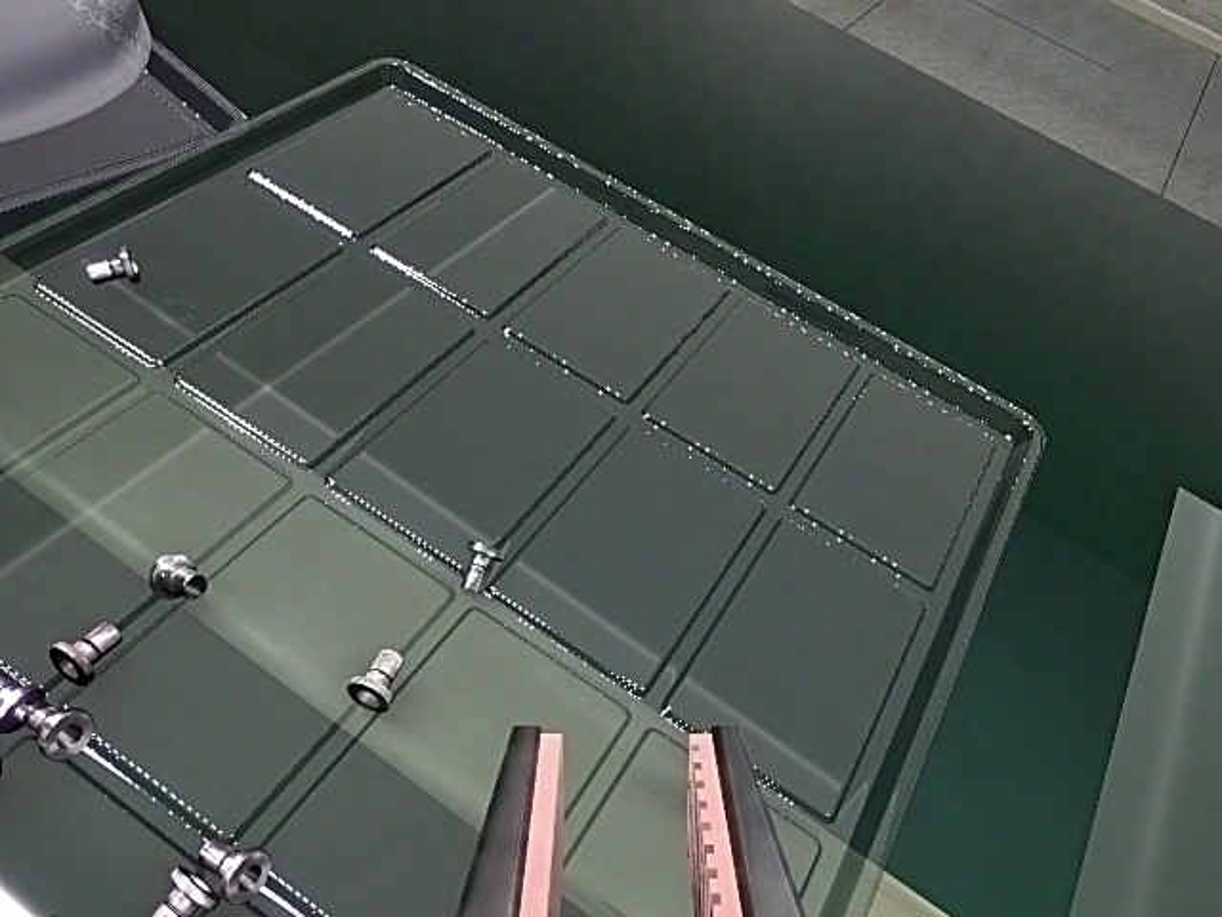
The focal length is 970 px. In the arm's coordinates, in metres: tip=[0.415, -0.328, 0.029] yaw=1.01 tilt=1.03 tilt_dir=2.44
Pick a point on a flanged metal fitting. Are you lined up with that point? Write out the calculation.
Flanged metal fitting: pixel (249, 874)
Where the gripper would land if lowered straight down: (557, 900)
Gap right in the image: about -0.054 m
Gap up in the image: about 0.000 m
Image right, in the arm's axes = (cos(yaw), sin(yaw)) = (cos(1.01), sin(1.01)) = (0.532, 0.847)
Image up, in the arm's axes = (-sin(yaw), cos(yaw)) = (-0.847, 0.532)
Move = gap right * image right + gap up * image up = -0.054 * (0.532, 0.847) + 0.000 * (-0.847, 0.532) = (-0.029, -0.046) m
New position = tip + move = (0.415, -0.328) + (-0.029, -0.046) = (0.386, -0.374) m
Distance to move = sqrt((-0.029)^2 + (-0.046)^2) = 0.054 m
Lined up (within 0.02 m)? 0.054 >= 0.02, so no
